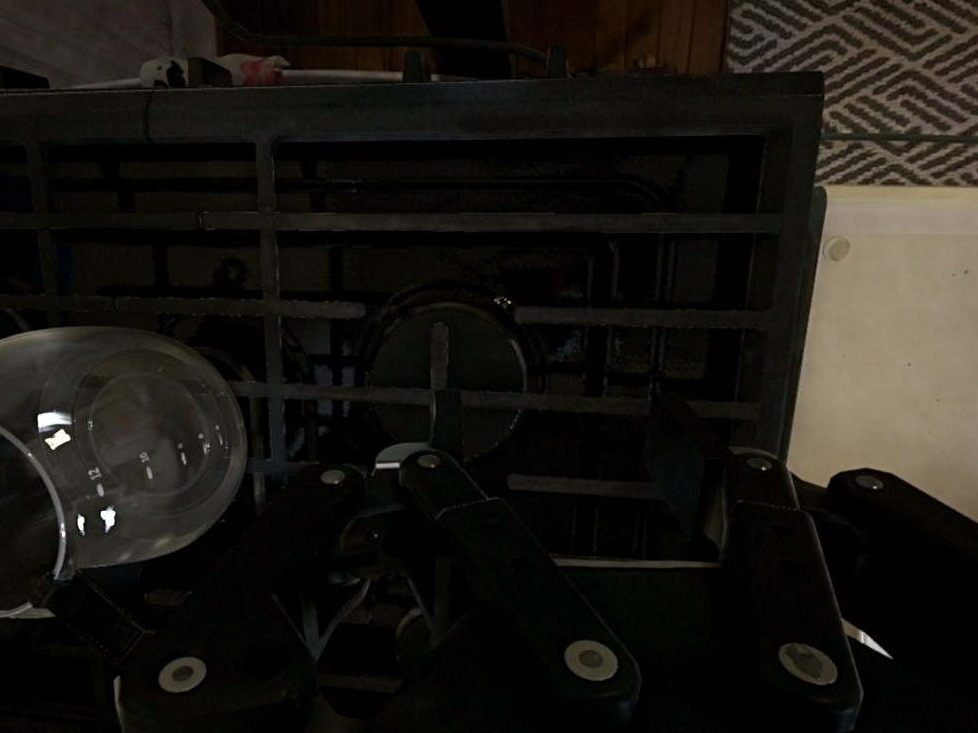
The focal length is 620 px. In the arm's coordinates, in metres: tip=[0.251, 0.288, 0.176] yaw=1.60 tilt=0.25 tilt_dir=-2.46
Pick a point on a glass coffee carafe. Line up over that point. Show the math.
Glass coffee carafe: pixel (142, 437)
Where the gripper would land: (544, 327)
Gap right in the picture ~ -0.188 m
Gap up in the picture ~ -0.042 m
Picture right, in the arm's axes = (cos(yaw), sin(yaw)) = (cos(1.60), sin(1.60)) = (-0.029, 1.000)
Picture up, in the arm's axes = (-sin(yaw), cos(yaw)) = (-1.000, -0.029)
Move = gap right * picture right + gap up * picture up = -0.188 * (-0.029, 1.000) + (-0.042) * (-1.000, -0.029) = (0.047, -0.187) m
Target = tip + move = (0.251, 0.288) + (0.047, -0.187) = (0.298, 0.101) m
Length of the move = sqrt(0.047**2 + (-0.187)**2) = 0.193 m
Lined up before the move (within 0.02 m)? 0.193 >= 0.02, so no
